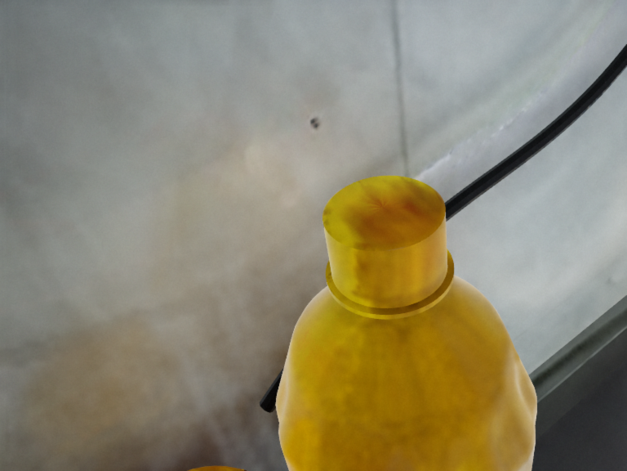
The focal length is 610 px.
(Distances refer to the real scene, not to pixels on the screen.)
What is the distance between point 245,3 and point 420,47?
0.068 meters

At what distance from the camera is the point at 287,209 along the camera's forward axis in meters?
0.197

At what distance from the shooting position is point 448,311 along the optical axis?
0.152 meters

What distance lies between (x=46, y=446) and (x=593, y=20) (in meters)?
0.255

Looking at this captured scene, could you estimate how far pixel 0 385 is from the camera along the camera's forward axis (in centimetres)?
16.4

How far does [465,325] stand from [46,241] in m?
0.108

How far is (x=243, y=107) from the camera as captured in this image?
17.0 centimetres

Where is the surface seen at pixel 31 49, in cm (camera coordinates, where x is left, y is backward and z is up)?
(6.1, -13.2, 4.0)

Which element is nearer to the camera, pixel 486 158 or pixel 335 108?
pixel 335 108

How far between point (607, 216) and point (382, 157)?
0.188 m

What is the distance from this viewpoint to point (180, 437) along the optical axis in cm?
21.4

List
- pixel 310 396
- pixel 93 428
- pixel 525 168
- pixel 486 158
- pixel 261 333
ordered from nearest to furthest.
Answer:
pixel 310 396
pixel 93 428
pixel 261 333
pixel 486 158
pixel 525 168

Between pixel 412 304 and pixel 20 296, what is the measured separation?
99 mm

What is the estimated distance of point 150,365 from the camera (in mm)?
192

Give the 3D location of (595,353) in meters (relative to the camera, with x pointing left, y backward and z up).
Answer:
(-0.175, -0.378, -0.073)

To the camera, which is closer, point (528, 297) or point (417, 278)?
point (417, 278)

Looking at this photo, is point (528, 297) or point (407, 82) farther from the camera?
point (528, 297)

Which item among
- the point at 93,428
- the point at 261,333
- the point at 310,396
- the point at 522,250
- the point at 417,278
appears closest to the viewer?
the point at 417,278

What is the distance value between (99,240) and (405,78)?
0.360ft

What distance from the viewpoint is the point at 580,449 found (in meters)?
0.374

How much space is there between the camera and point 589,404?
0.397 meters

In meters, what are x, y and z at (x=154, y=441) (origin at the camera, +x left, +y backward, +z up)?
(0.054, -0.208, -0.070)

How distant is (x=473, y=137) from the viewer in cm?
23.6
